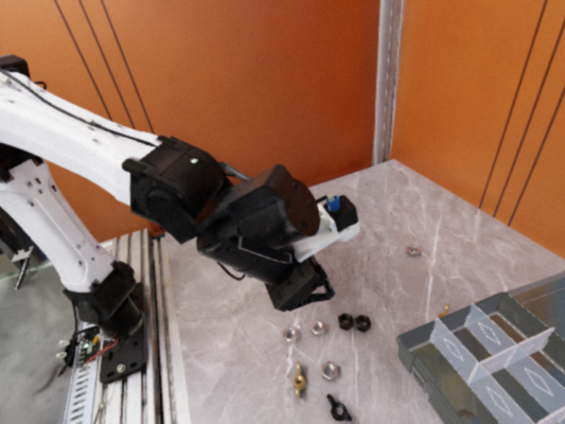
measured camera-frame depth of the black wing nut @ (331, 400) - 41.1 centimetres
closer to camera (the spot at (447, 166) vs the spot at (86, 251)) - The spot at (86, 251)
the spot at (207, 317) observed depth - 56.6 centimetres
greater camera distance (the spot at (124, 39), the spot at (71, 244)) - The spot at (124, 39)
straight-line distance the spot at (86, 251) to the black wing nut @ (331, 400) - 39.7 centimetres
